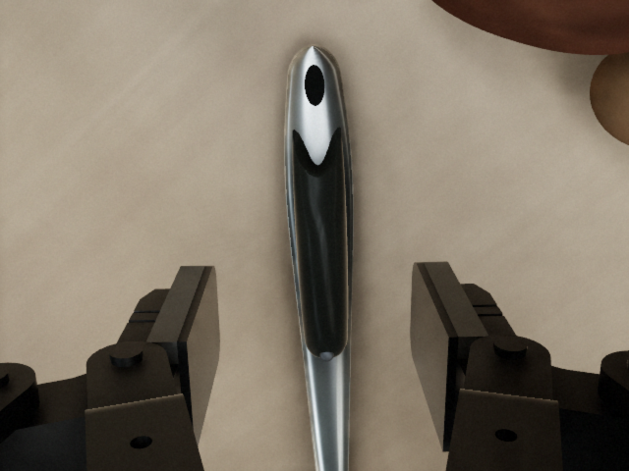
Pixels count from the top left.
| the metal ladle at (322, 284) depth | 9 inches |
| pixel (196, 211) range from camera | 9 inches |
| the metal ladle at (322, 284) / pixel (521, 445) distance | 5 inches |
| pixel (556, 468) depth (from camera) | 3 inches |
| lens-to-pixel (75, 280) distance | 9 inches |
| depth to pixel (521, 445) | 3 inches |
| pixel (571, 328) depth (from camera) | 10 inches |
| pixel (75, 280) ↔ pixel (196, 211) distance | 2 inches |
